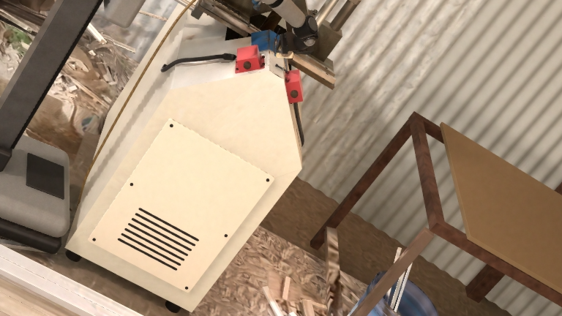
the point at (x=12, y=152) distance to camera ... 3.79 m.
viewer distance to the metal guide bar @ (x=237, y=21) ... 3.86 m.
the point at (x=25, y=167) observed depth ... 3.91 m.
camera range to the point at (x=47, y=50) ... 3.58 m.
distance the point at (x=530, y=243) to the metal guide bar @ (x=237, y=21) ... 1.50 m.
